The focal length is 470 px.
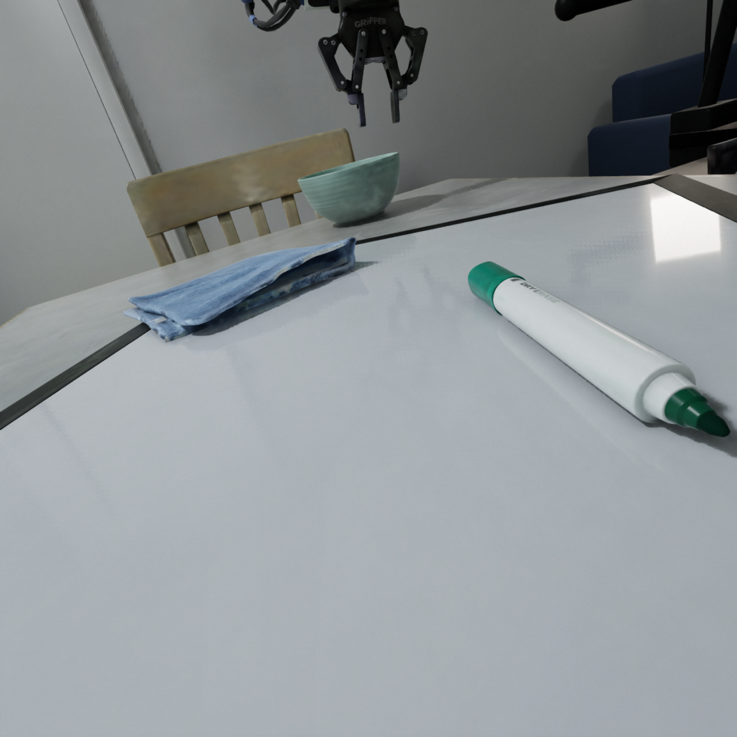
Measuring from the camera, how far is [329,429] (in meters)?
0.171

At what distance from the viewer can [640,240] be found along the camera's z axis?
27.2 cm

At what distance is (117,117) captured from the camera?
1818 millimetres

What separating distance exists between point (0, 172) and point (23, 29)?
0.499 meters

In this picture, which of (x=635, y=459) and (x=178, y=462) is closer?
(x=635, y=459)

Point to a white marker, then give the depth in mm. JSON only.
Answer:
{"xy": [588, 337], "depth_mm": 150}

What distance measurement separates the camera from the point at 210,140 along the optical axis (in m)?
2.017

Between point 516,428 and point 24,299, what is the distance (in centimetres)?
232.1

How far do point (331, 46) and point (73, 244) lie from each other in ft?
5.809

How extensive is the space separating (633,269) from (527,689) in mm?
213

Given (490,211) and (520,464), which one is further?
(490,211)

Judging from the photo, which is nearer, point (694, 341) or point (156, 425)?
point (694, 341)

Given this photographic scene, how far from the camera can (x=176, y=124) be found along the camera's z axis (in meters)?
1.959

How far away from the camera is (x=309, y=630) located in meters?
0.102

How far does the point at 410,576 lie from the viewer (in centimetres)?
10.8

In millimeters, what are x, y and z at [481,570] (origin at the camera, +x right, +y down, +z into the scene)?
(25, 45, 104)

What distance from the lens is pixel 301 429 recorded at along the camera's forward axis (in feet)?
0.577

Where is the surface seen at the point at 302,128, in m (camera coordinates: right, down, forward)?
(-0.296, -1.080, 2.114)

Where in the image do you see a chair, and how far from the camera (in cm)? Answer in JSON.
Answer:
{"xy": [272, 176], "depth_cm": 91.5}

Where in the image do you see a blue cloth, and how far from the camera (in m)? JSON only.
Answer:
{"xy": [198, 295], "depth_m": 0.359}

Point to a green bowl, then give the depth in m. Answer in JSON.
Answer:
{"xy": [353, 192], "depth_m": 0.625}
